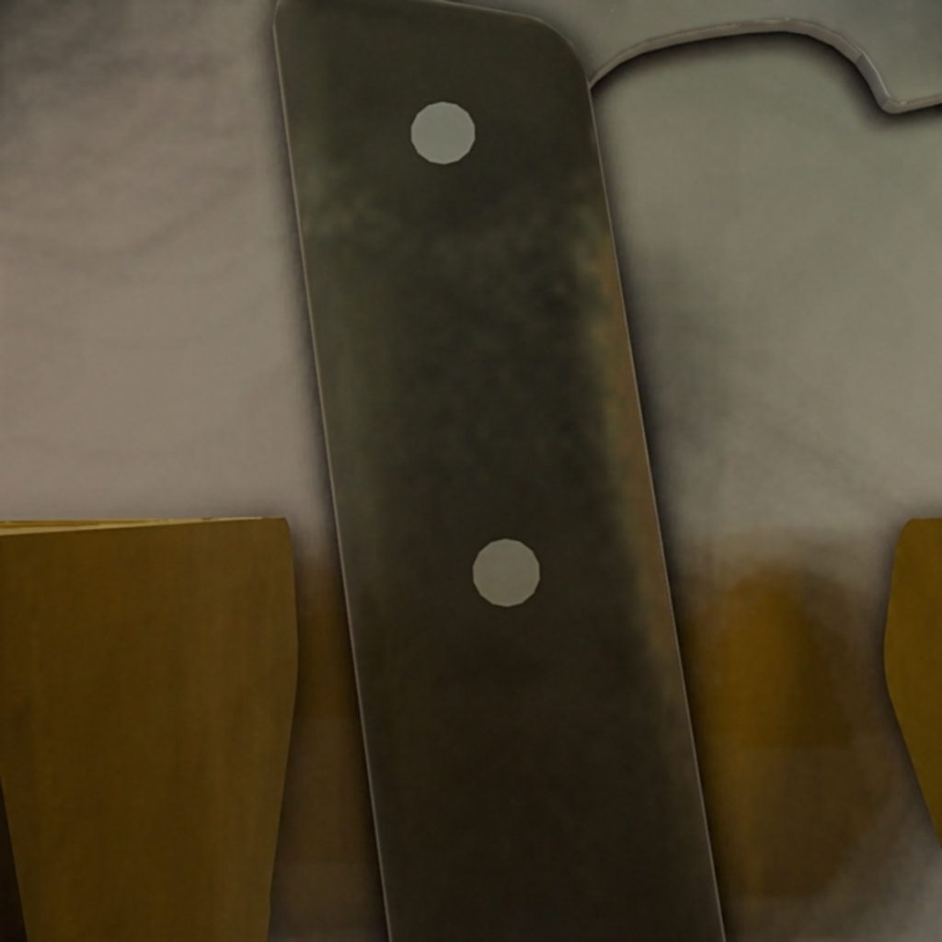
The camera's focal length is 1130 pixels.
fingertip-to-spot at column 730, row 297 distance:
0.037 m
the spot at column 424, row 50 L/R of the gripper:
Left
the spot at column 832, row 372 offset from gripper (L/R):
Right: 0.026 m
